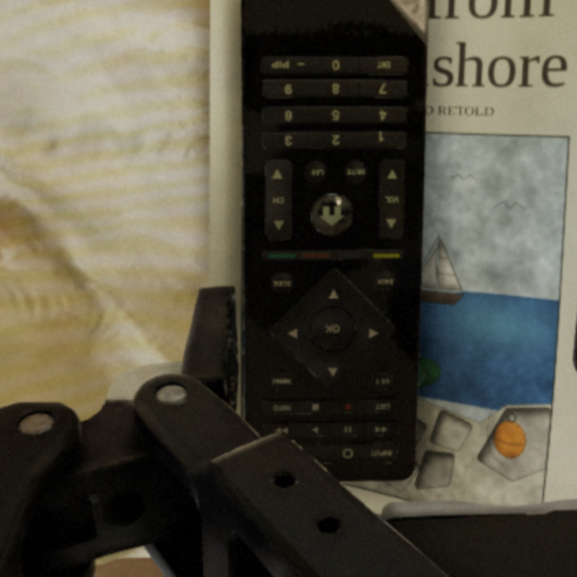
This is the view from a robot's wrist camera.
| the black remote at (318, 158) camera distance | 0.229 metres |
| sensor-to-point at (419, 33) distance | 0.219 metres |
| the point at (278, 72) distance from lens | 0.221 metres |
